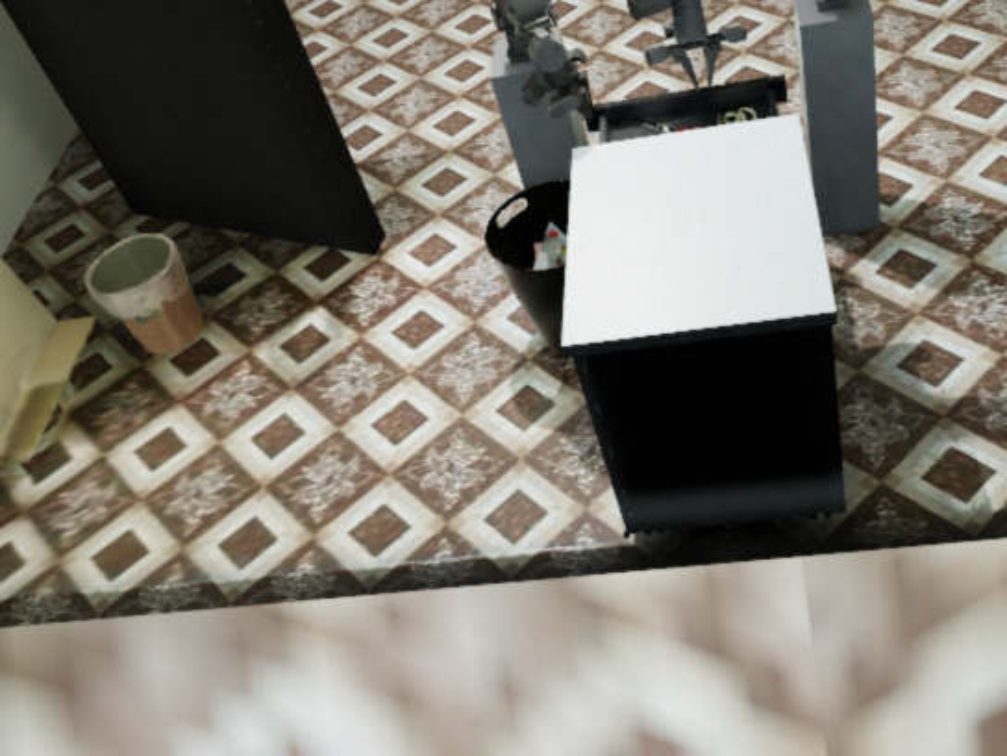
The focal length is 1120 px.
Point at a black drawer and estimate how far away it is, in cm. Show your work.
Pixel: (706, 110)
Edges: (586, 126), (786, 94)
Apparent size = sqrt((786 - 586)^2 + (126 - 94)^2) = 203 px
Real size ≈ 38.6 cm
Distance from the camera = focal length * real size / apparent size = 1120 * 38.6 / 203 = 213.0 cm
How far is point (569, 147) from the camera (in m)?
2.370
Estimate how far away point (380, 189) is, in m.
2.991
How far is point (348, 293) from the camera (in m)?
2.711
